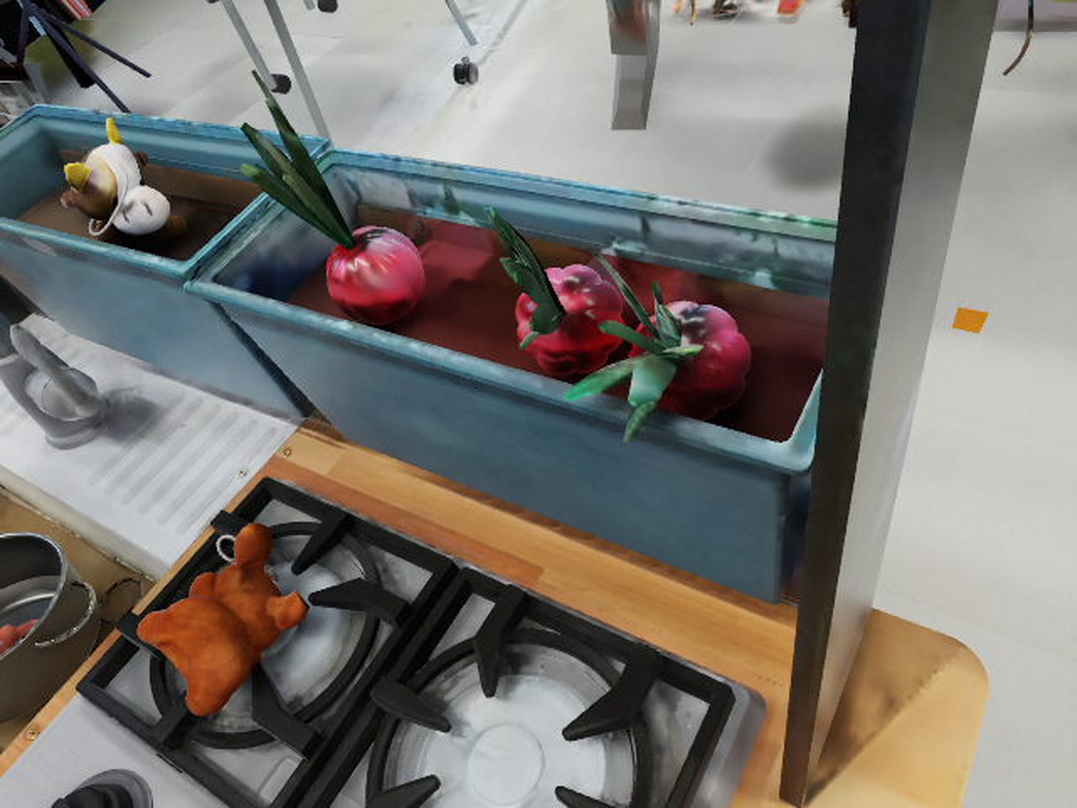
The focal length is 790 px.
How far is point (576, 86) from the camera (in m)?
1.988
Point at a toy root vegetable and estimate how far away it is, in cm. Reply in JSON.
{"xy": [362, 276], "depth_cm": 31.2}
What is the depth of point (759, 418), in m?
0.264
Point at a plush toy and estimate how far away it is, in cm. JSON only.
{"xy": [111, 170], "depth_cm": 38.8}
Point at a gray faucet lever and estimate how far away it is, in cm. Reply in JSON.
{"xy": [53, 388], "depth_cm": 48.3}
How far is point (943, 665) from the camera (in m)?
0.331
